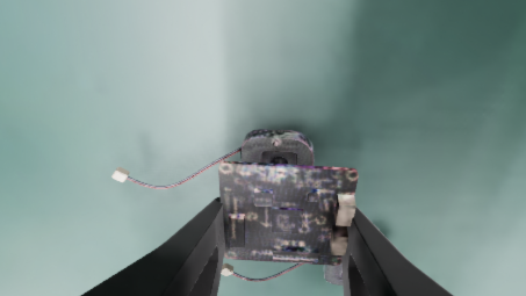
The range from the camera to the dark circuit board is 4 in.
